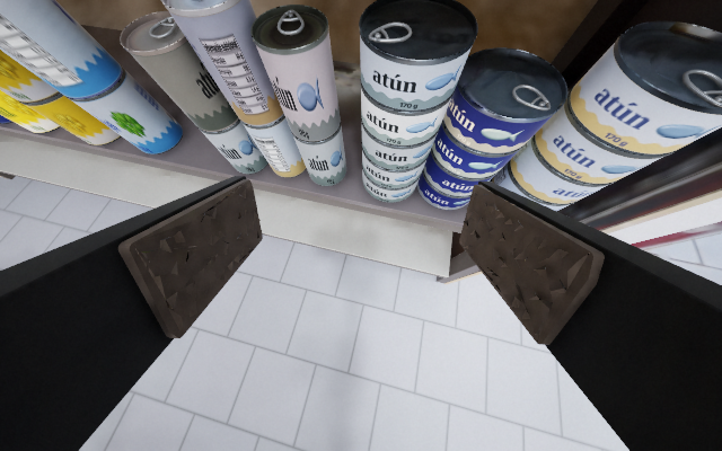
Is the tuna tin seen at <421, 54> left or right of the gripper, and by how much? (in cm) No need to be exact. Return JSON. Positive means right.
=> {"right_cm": 4}
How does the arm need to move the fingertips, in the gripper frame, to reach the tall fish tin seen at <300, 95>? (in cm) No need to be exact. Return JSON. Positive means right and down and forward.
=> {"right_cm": -5, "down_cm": -5, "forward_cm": 14}
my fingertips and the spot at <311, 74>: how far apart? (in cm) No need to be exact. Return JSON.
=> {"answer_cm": 16}
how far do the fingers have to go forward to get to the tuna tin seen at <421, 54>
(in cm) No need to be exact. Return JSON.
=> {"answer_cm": 10}
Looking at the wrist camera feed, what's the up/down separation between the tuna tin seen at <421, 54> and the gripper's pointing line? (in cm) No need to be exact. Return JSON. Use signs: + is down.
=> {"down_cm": -7}
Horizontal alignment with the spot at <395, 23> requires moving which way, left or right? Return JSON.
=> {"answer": "right"}
